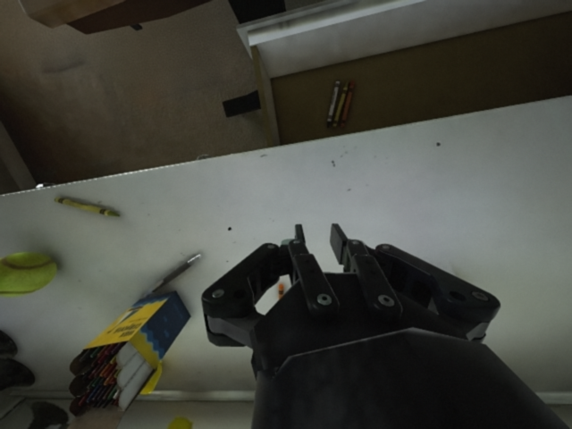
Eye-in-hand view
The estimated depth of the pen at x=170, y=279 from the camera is 27.4 centimeters.
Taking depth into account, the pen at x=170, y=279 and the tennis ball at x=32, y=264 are 19.4 centimeters apart.
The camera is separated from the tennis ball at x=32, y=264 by 26.1 centimeters.
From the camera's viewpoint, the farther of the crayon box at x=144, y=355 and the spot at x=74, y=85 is the spot at x=74, y=85.
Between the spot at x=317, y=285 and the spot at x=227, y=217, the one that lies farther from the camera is the spot at x=227, y=217.
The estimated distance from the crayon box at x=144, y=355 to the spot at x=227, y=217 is 20.0 centimeters.
